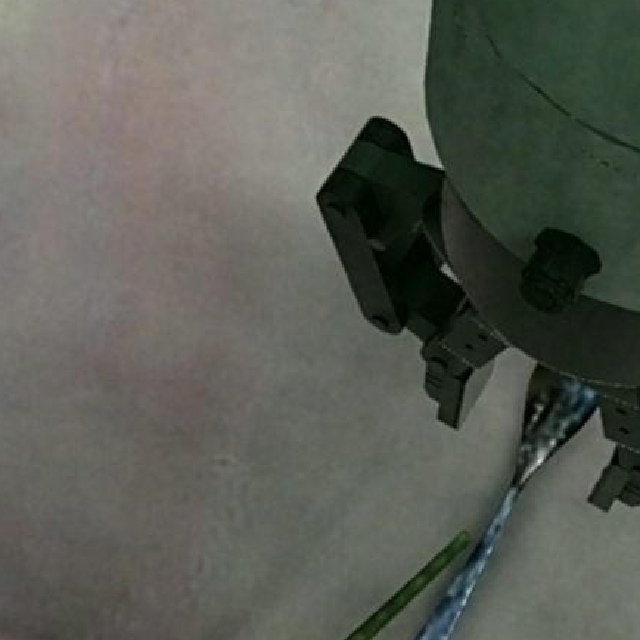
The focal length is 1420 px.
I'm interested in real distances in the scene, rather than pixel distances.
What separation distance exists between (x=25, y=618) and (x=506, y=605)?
157mm

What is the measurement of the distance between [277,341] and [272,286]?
0.74 inches

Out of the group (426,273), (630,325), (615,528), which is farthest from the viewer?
(615,528)

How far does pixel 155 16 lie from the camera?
1.649 feet

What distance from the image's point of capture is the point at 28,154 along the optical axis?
49.9cm

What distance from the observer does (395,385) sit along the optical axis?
0.466m

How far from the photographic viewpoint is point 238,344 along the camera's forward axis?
1.564 feet

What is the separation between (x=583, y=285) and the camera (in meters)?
0.223

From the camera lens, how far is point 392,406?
465 millimetres

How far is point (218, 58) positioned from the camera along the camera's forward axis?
496mm

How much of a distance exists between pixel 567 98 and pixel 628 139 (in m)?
0.010

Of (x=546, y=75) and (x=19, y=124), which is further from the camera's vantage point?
(x=19, y=124)

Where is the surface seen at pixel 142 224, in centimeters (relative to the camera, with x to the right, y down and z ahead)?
(-6.0, -3.2, 49.0)

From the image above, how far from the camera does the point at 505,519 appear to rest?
0.446m

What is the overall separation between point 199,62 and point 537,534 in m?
0.198

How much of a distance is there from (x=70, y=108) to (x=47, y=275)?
5.9 centimetres

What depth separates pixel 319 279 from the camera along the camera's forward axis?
1.563ft

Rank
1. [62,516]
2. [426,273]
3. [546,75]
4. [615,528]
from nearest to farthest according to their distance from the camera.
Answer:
[546,75]
[426,273]
[615,528]
[62,516]

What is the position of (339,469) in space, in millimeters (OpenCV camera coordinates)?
(7, 49, 464)

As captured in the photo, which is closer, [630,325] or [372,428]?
[630,325]

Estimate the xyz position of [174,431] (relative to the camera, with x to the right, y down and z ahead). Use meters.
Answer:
(-0.048, 0.037, 0.475)

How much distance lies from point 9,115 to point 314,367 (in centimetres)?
14.0
